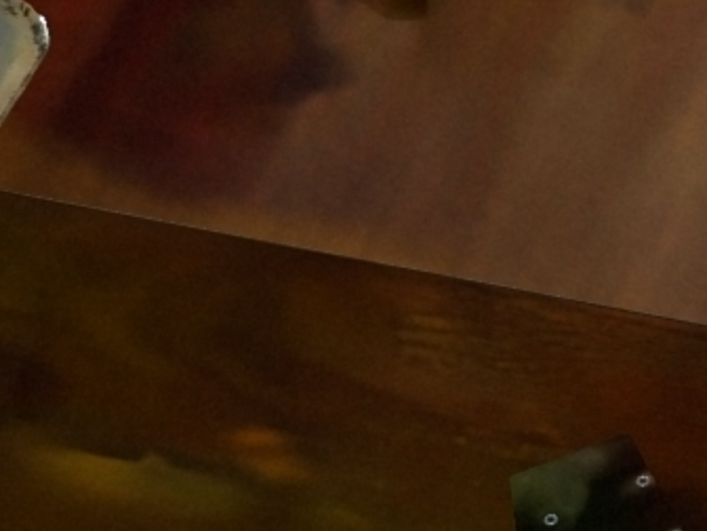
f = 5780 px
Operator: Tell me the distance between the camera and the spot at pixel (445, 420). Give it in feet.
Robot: 7 feet
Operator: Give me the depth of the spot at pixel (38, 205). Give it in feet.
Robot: 7 feet
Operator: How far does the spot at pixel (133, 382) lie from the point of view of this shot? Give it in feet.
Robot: 7 feet
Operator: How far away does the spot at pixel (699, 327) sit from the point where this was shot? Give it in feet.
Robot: 7 feet
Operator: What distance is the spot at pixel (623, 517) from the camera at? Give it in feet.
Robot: 7 feet
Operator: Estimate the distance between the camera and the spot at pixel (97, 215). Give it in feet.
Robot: 7 feet
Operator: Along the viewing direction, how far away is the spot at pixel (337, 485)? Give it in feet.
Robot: 7 feet
